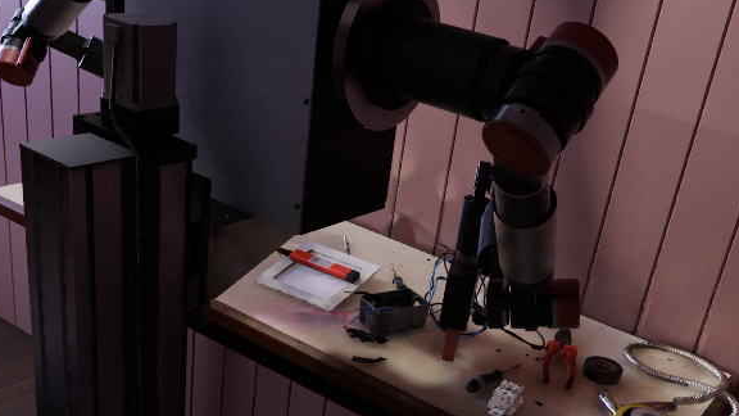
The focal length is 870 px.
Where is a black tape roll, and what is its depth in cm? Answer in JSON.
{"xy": [610, 375], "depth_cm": 143.1}
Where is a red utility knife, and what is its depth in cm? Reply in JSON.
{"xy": [317, 262], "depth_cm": 159.8}
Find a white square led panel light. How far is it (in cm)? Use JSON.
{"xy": [300, 286], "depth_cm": 157.0}
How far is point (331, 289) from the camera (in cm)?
157.0
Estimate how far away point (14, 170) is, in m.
2.535
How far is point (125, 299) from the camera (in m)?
0.943
